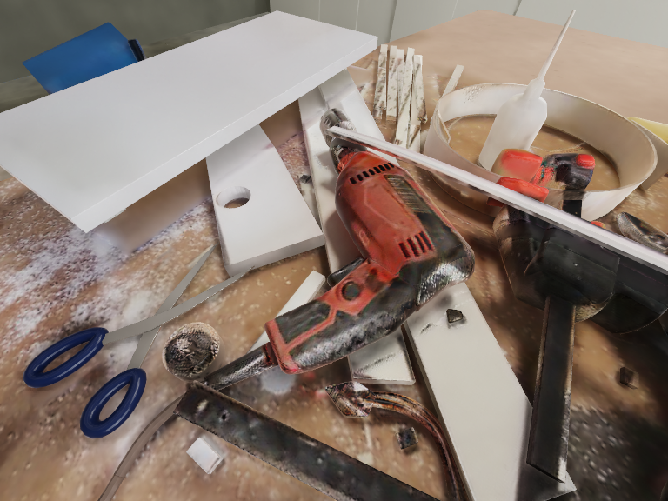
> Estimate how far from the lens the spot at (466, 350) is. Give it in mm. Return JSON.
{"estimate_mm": 201}
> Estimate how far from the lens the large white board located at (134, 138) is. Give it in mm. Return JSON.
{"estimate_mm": 268}
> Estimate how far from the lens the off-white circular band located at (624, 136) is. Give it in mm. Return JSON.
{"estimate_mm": 349}
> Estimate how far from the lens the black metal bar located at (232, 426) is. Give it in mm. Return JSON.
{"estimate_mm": 147}
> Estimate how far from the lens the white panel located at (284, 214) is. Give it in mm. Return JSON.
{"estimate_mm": 286}
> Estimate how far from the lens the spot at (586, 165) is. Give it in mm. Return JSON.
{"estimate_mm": 271}
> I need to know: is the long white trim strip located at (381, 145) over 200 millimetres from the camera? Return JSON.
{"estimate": true}
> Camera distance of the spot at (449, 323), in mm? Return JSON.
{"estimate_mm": 213}
